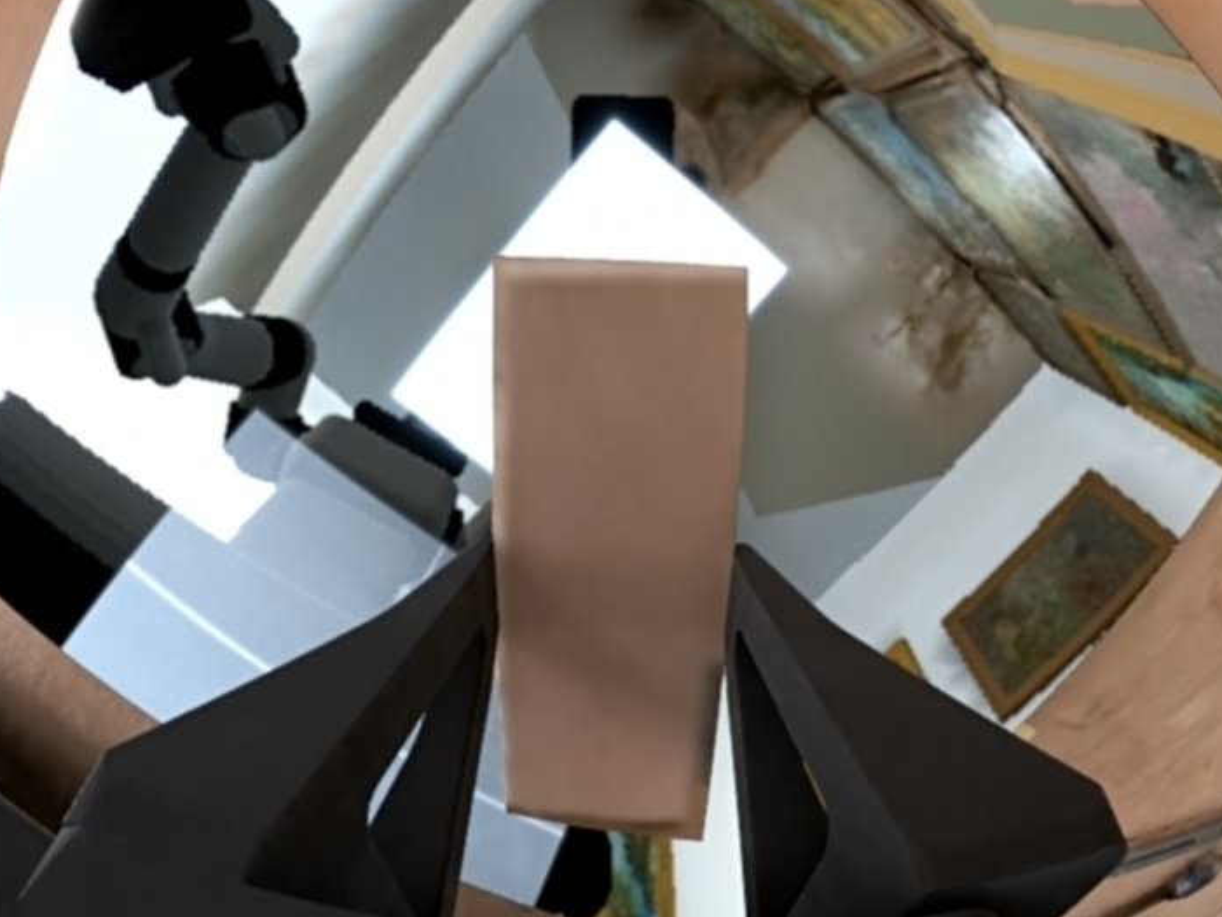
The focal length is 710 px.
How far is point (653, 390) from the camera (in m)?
0.102
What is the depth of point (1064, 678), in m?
0.173
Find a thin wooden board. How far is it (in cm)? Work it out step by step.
Position in the image: (601, 744)
Opposite edges: (494, 544), (733, 552)
Apparent size = sqrt((733 - 494)^2 + (552 - 544)^2) = 239 px
Real size ≈ 3.8 cm
Distance = focal length * real size / apparent size = 710 * 3.8 / 239 = 11.3 cm
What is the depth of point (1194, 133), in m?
0.128
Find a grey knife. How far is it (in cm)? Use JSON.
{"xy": [1217, 828], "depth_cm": 20.2}
